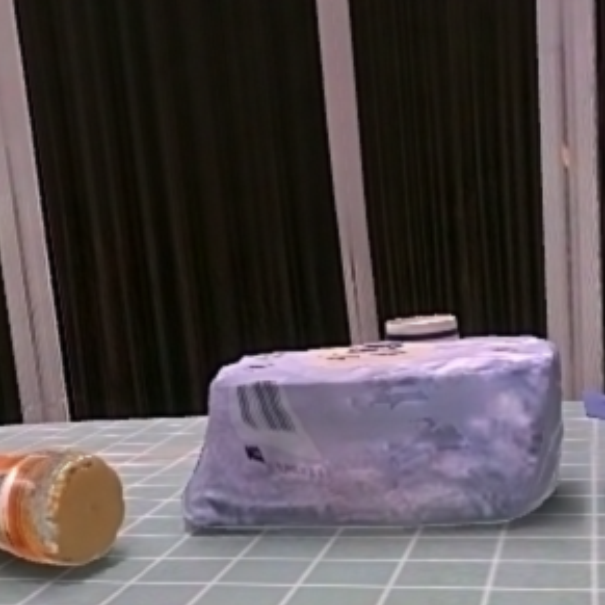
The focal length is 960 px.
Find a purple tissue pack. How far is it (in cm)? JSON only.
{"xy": [373, 448], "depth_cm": 55.8}
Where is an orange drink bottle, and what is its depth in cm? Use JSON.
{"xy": [36, 485], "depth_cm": 52.3}
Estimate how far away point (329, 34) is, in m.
1.324
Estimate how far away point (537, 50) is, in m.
0.948
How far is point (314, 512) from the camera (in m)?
0.563
